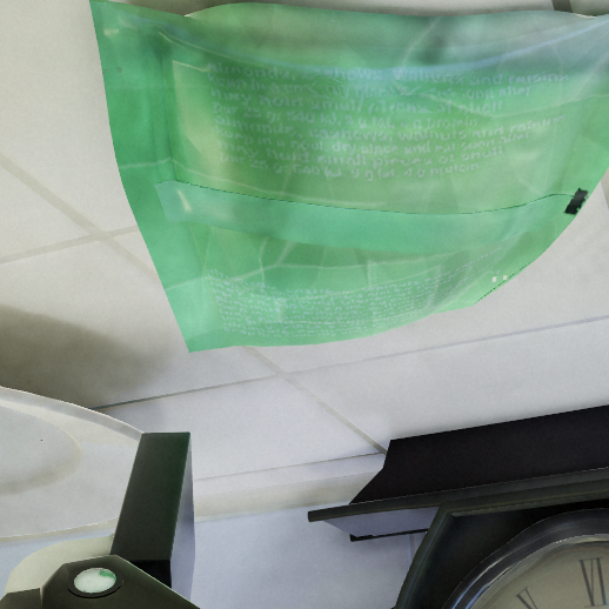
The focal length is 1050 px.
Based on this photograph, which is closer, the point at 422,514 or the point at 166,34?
the point at 166,34

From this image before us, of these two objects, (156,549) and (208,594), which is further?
(208,594)

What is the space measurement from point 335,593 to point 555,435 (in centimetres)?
13.5

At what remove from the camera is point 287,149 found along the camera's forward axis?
0.174m

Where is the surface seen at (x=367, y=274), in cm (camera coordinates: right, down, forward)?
(1.1, -0.5, 19.2)

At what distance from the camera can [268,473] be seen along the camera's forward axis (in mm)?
461

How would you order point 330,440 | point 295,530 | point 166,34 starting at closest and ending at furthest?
point 166,34, point 330,440, point 295,530

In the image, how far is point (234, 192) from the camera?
0.179 m

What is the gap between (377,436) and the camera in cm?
41.5

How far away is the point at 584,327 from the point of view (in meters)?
0.316

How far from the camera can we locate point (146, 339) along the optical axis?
0.307m

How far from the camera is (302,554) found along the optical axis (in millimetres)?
476

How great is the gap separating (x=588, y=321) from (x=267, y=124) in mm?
171

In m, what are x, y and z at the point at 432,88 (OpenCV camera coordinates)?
(0.021, -0.036, 0.174)

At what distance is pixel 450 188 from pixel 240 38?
0.151 feet

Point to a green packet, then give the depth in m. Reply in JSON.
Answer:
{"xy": [368, 223], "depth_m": 0.184}

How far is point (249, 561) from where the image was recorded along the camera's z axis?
485 mm

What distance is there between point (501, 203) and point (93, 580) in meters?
0.112
